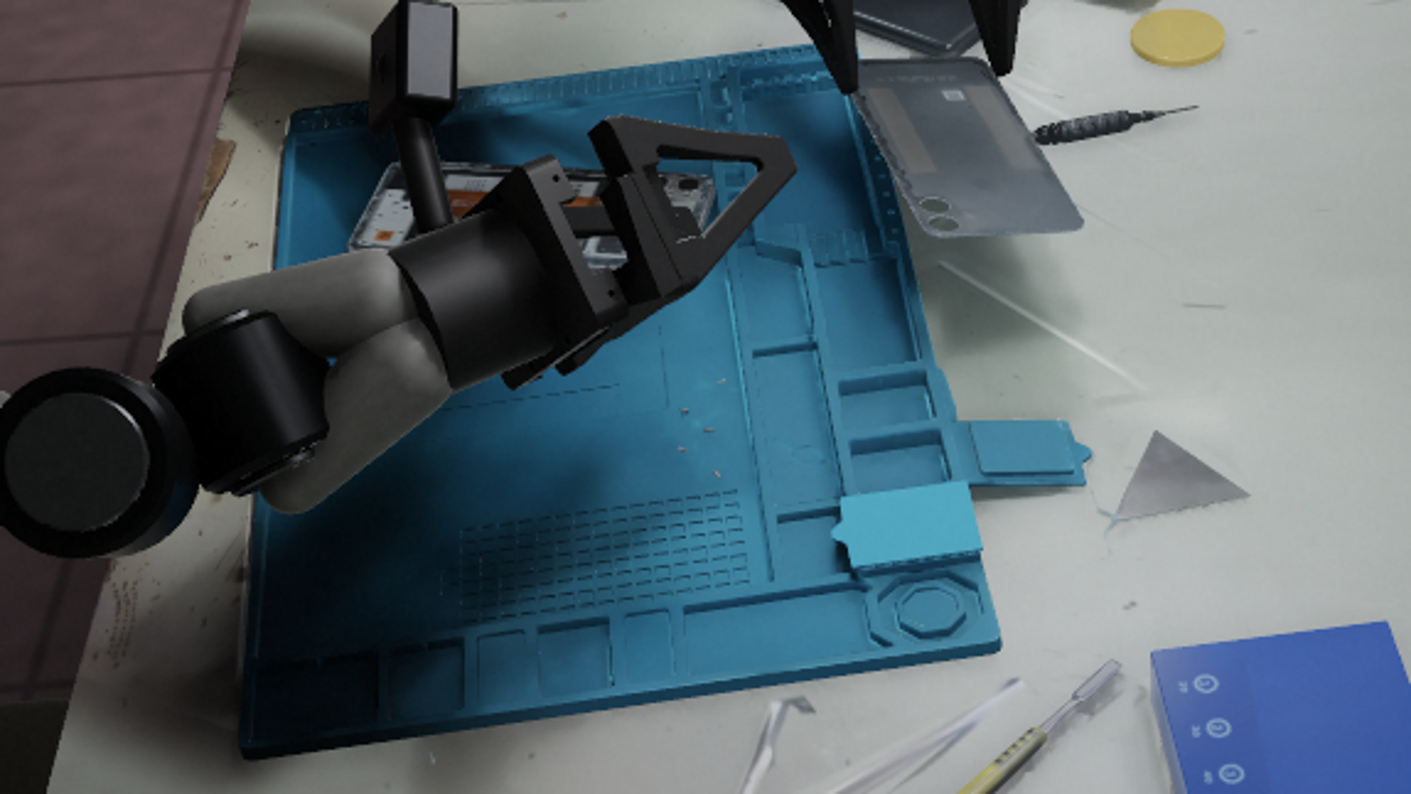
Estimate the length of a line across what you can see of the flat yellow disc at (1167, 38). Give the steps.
Physical size: about 4.9 cm
Opposite edges: (1130, 38), (1223, 38)
Apparent size = 1223 - 1130 = 93 px
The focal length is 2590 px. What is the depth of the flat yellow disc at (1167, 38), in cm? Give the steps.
Depth = focal length * physical size / apparent size = 2590 * 4.9 / 93 = 136.5 cm
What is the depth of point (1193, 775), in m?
0.940
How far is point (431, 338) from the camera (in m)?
0.909
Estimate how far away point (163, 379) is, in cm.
90.3
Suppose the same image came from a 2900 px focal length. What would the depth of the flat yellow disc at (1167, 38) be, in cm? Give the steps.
Depth = focal length * physical size / apparent size = 2900 * 4.9 / 93 = 152.8 cm
